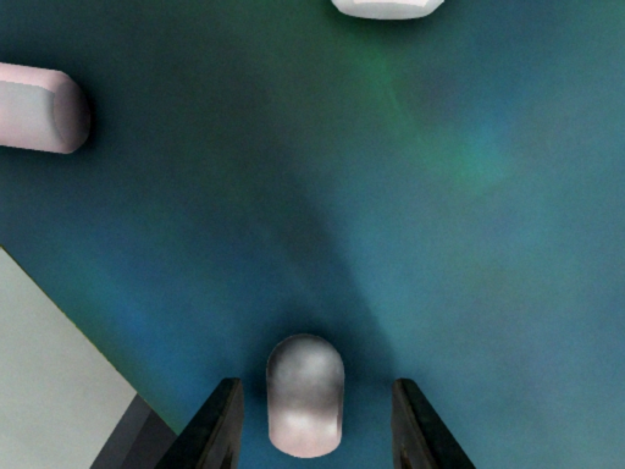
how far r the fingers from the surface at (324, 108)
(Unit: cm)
Approximately 7.5 cm.

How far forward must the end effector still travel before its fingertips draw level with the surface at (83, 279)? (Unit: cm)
Approximately 1.0 cm.

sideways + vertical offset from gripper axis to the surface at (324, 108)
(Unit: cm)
0.1 cm right; 7.2 cm up.

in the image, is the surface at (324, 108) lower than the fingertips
No.

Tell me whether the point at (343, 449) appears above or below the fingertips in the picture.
Below.

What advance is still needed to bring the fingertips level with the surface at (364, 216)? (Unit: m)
Approximately 0.014 m.

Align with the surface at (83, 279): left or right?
Left.

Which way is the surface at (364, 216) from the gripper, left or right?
Right.

